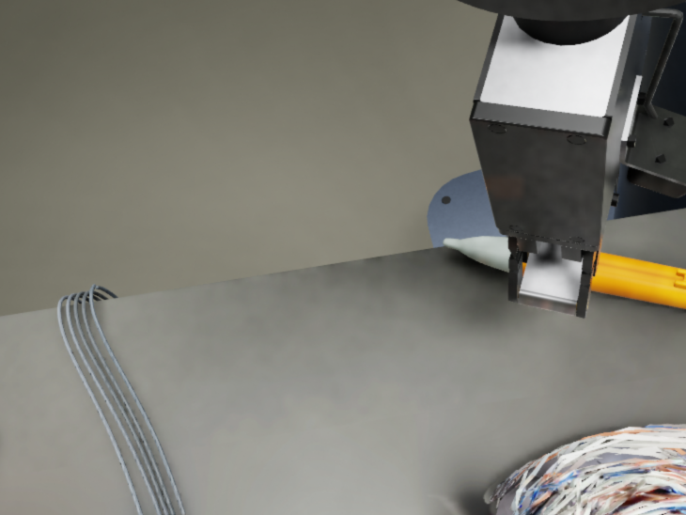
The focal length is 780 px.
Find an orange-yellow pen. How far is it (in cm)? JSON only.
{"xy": [628, 285], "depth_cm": 43.1}
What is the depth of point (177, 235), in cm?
148.3
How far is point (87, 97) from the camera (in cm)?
171.4
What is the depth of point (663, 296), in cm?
42.6
